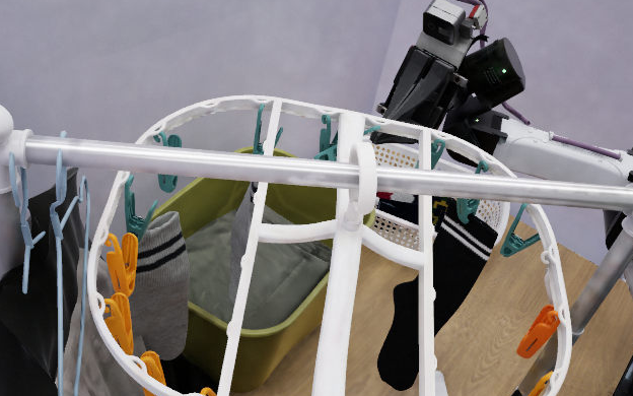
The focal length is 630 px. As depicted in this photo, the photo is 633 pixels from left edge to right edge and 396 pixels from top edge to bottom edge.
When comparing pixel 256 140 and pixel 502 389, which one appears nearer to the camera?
pixel 256 140

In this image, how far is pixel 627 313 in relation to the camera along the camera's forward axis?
1.21 metres

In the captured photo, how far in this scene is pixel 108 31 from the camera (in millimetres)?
801

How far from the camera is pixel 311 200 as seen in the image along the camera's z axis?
114.1 cm

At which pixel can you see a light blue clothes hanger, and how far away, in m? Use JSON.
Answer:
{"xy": [30, 243], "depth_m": 0.490}

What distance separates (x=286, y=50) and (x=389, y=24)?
1.170ft

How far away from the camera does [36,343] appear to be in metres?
0.46

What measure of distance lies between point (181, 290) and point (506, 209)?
0.76 m

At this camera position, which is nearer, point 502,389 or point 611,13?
point 502,389

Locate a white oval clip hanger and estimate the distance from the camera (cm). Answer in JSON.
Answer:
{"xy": [346, 267], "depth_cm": 50.6}

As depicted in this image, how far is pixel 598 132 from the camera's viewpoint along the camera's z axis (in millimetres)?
1246

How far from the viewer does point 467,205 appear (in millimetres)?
674

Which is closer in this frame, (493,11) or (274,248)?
(274,248)

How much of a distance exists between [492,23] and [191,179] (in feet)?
2.23

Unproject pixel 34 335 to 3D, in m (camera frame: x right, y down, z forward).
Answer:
(-0.206, 0.101, 0.463)

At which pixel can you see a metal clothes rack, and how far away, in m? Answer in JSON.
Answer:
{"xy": [138, 159], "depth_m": 0.442}

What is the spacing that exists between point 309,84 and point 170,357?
665 mm

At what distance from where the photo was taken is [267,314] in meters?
0.95

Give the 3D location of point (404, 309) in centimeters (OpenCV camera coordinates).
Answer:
(11.5, 14.6, 83.0)

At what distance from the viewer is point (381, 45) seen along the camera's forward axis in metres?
1.42
